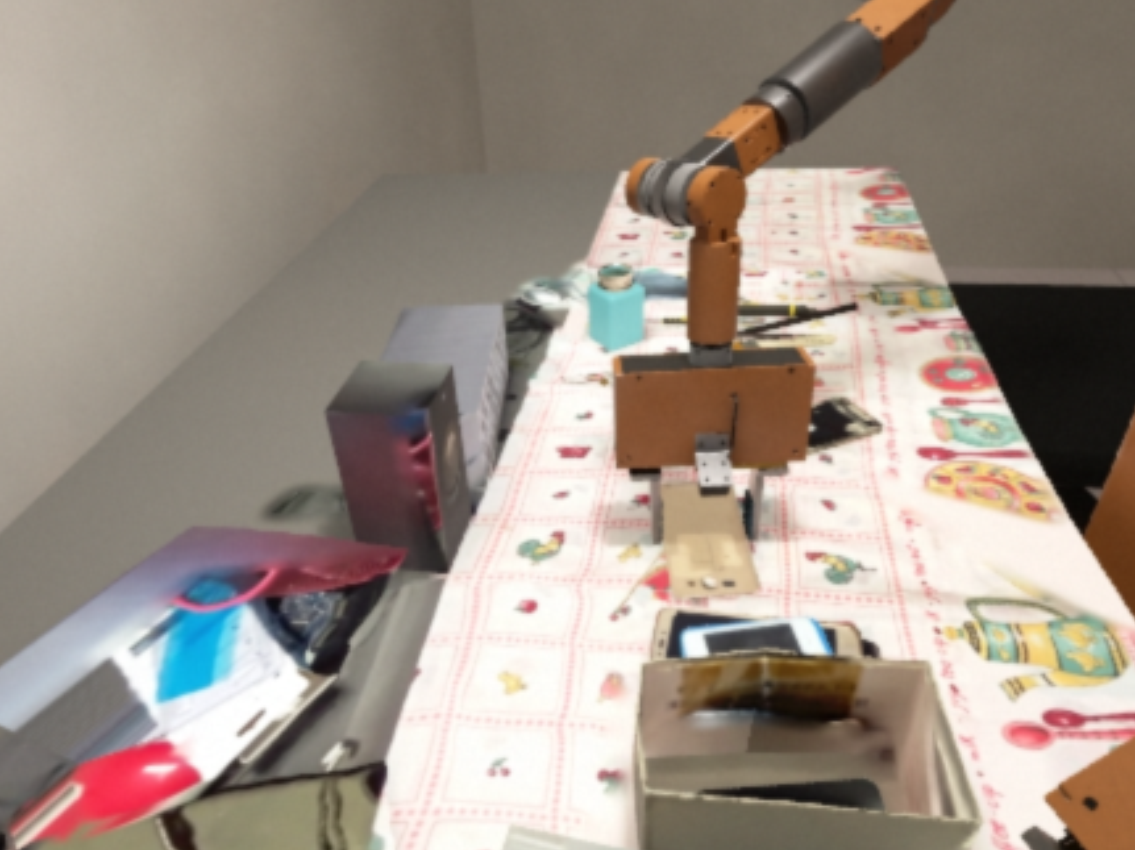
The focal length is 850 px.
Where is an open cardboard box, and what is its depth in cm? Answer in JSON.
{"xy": [712, 696], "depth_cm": 56.2}
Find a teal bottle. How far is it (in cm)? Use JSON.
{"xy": [628, 306], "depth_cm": 104.4}
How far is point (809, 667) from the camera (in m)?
0.542
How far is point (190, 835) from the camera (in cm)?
56.5
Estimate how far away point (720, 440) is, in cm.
70.9
